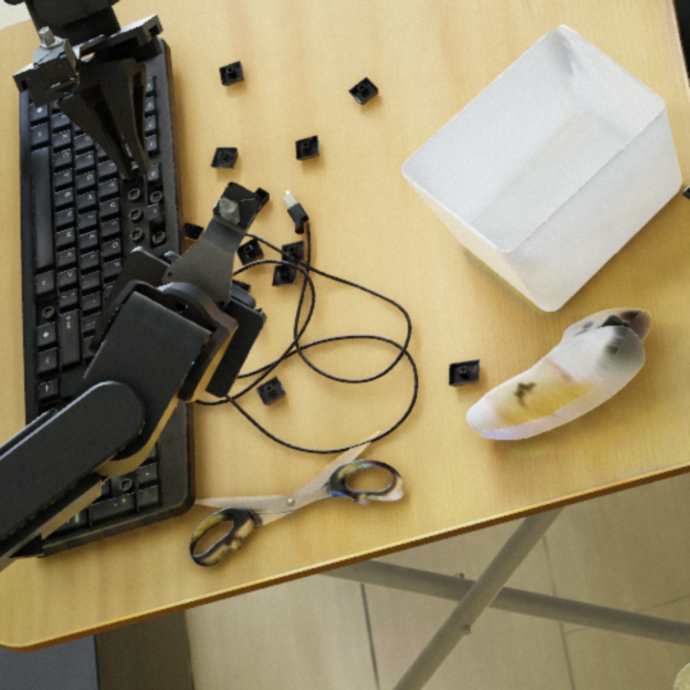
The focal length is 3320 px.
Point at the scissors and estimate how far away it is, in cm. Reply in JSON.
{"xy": [241, 527], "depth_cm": 232.7}
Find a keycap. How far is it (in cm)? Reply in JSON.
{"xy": [468, 372], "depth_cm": 232.7}
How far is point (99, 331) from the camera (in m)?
2.146
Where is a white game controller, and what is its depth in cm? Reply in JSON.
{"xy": [558, 378], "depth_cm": 225.1}
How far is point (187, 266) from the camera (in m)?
2.226
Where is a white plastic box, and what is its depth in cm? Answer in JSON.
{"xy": [562, 193], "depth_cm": 237.9}
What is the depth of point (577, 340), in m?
2.250
